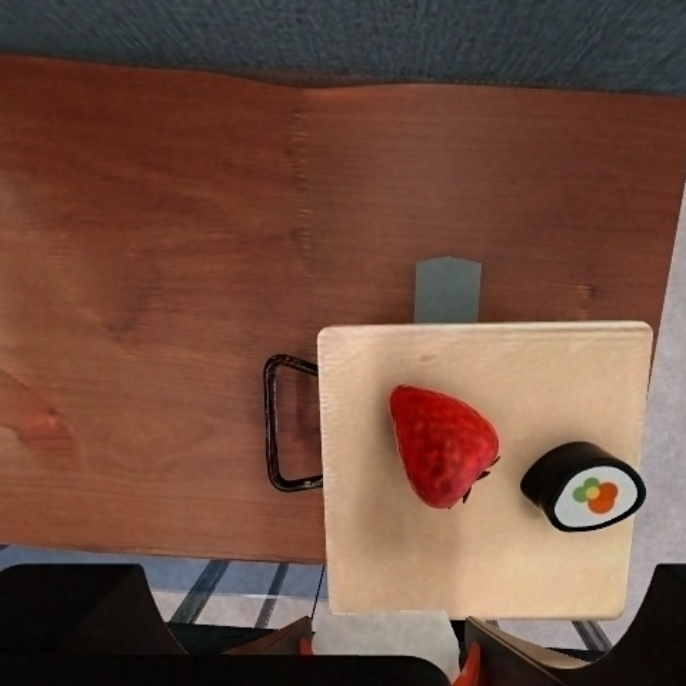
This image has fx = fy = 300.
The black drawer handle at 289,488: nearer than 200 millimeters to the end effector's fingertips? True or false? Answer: True.
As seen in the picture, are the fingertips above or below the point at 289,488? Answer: Below.
